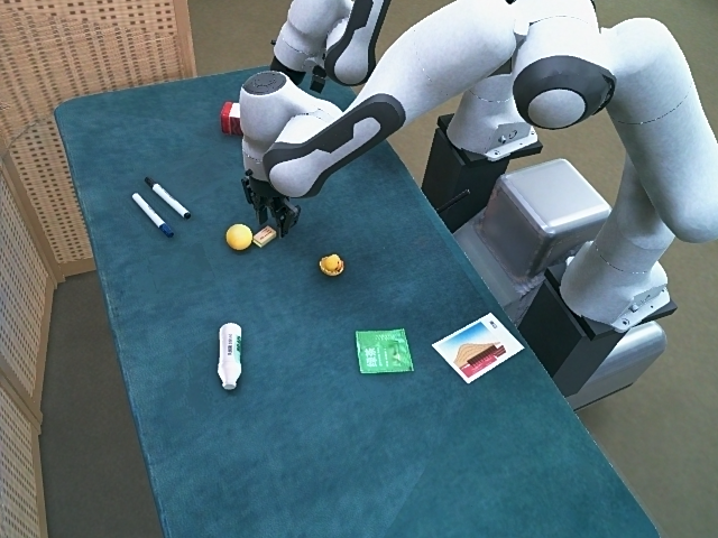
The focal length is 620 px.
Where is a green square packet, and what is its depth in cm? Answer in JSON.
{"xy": [373, 344], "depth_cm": 112.0}
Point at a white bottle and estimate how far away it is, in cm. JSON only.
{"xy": [231, 356], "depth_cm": 104.3}
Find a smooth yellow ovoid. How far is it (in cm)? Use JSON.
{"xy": [236, 234], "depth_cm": 120.0}
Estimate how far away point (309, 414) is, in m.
1.032
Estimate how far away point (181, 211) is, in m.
1.262
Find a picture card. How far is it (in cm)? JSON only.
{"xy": [472, 354], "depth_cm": 113.3}
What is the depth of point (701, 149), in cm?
86.0
